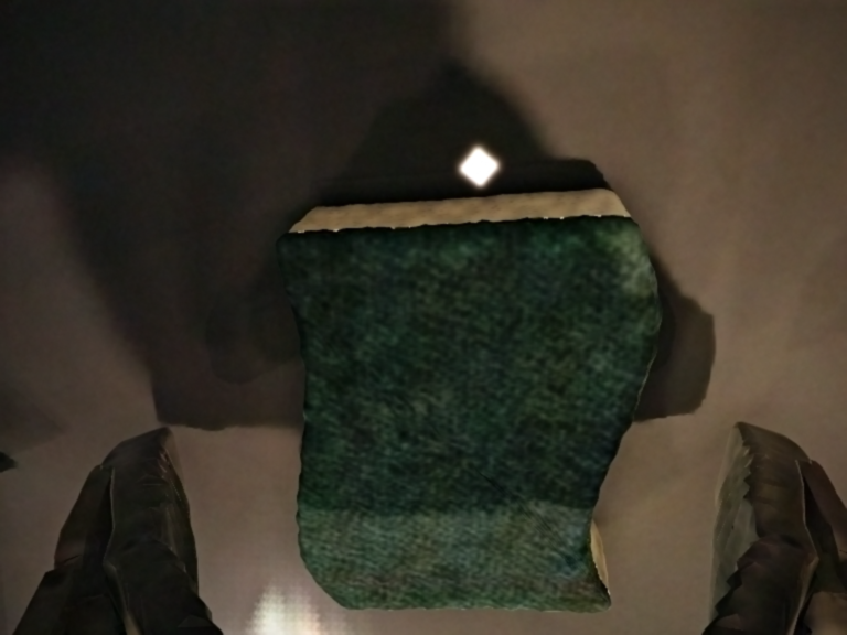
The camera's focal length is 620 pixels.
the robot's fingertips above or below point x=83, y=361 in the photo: below
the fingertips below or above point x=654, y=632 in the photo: above
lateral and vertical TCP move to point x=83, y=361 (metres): 0.093 left, 0.012 up
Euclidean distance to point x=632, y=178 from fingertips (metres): 0.073
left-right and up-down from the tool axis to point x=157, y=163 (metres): 0.064 left, 0.061 up
